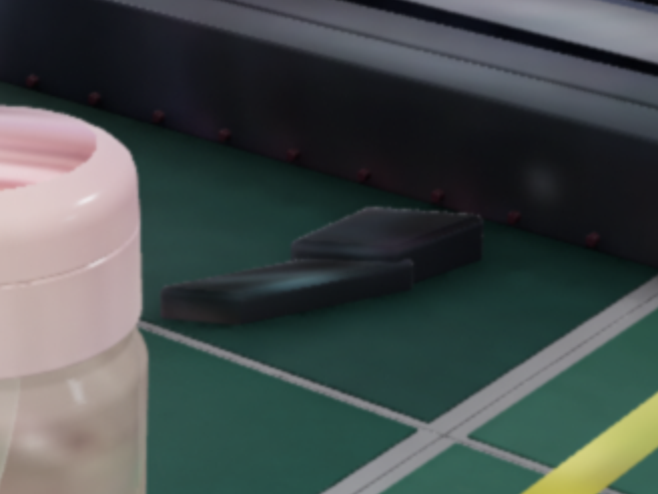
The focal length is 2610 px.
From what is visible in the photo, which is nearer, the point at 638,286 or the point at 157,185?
the point at 638,286

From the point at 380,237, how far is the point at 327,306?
38 mm

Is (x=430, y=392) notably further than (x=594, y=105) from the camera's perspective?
No

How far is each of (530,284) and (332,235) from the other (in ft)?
0.270

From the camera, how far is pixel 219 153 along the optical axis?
1.163 metres

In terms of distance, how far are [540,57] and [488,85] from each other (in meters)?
0.044

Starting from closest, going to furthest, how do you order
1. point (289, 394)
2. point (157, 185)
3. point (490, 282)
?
point (289, 394), point (490, 282), point (157, 185)

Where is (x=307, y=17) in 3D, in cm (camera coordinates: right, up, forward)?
(-0.9, 10.3, 116.6)

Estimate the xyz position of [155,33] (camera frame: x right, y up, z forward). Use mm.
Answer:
(-78, 96, 1171)

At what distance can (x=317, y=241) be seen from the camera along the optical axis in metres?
1.030

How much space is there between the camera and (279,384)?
95.8cm

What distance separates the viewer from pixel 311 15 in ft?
3.835

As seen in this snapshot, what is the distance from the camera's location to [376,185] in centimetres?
112.7

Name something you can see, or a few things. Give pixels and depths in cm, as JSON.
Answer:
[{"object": "black rail", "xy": [548, 149], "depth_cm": 107.1}]

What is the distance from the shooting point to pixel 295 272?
1018mm

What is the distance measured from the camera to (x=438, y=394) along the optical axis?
37.60 inches

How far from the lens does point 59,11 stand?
47.23 inches

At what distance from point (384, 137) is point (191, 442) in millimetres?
243
